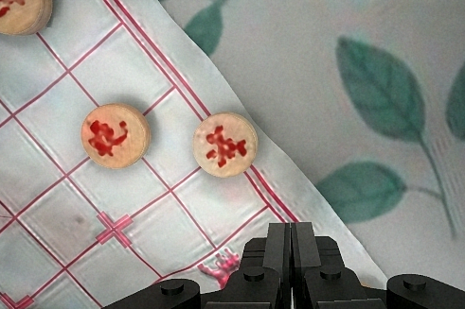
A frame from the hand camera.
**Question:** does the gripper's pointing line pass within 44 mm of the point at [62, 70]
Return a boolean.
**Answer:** False

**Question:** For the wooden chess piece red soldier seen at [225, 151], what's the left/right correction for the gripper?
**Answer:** 24 mm to the left

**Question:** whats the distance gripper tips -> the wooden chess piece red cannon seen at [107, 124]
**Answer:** Approximately 86 mm

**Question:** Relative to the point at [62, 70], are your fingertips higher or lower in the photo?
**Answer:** Lower

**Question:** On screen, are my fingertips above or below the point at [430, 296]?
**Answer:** Above

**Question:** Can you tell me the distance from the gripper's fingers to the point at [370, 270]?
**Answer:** Approximately 65 mm

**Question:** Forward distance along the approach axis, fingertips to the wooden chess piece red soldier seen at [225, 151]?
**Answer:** Approximately 38 mm

